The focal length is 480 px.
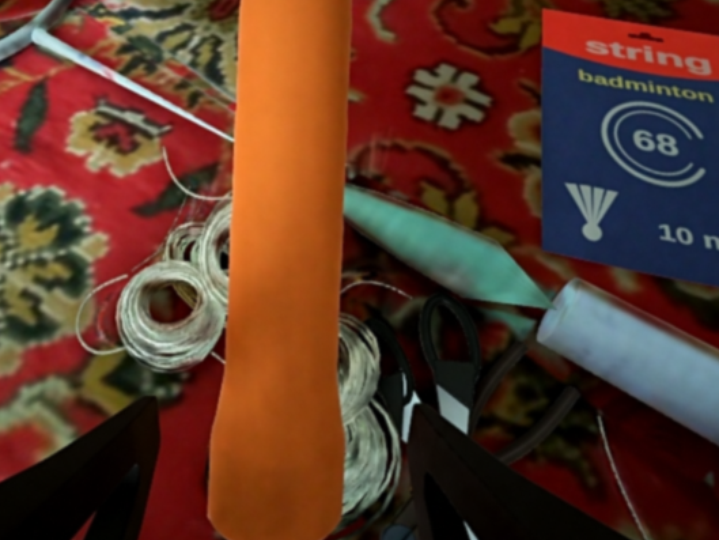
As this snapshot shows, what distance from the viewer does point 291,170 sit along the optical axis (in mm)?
90

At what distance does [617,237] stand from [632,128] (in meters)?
0.072

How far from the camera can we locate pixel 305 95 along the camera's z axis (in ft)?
0.296

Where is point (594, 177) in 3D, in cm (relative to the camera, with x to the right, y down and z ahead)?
(11.9, -4.8, 26.3)

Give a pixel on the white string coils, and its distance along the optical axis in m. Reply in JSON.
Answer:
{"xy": [212, 323], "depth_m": 0.189}

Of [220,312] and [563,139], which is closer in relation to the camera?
[220,312]

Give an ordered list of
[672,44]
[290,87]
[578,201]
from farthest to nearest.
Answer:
1. [672,44]
2. [578,201]
3. [290,87]

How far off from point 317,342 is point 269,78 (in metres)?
0.052

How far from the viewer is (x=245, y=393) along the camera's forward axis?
9.3 centimetres

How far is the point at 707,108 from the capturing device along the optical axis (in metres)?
0.293

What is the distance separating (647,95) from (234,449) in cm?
30.5

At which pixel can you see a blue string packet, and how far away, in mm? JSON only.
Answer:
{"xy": [697, 174], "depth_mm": 272}

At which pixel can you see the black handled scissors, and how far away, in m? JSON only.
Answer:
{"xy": [451, 397], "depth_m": 0.200}

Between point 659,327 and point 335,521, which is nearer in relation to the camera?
point 335,521

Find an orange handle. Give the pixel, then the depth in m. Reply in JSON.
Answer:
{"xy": [269, 294], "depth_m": 0.091}

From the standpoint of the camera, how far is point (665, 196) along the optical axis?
0.264 meters

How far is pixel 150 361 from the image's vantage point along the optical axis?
0.177 meters

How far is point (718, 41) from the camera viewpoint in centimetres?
32.3

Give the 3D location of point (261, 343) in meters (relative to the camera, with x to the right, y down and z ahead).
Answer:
(-0.019, 0.014, 0.091)

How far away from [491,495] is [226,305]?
0.139 m

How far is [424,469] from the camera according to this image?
0.102 meters
